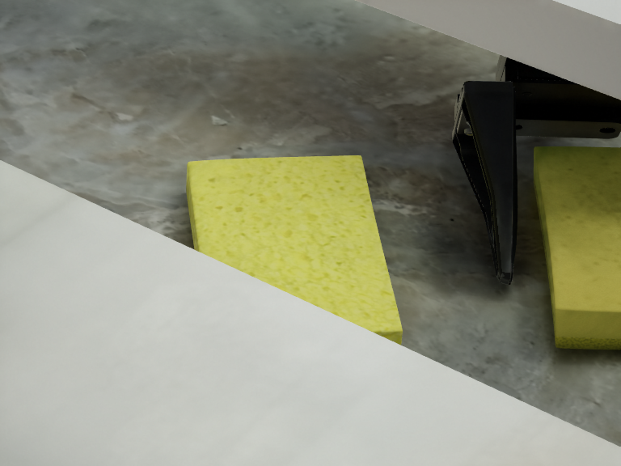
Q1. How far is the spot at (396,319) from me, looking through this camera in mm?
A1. Roughly 858mm from the viewpoint.

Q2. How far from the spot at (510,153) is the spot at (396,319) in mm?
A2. I'd say 87mm.

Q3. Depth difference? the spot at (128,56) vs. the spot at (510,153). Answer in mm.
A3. About 145mm.

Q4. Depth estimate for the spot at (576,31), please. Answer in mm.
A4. The spot at (576,31) sits about 404mm away.

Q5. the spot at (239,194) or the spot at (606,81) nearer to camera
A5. The spot at (606,81) is in front.

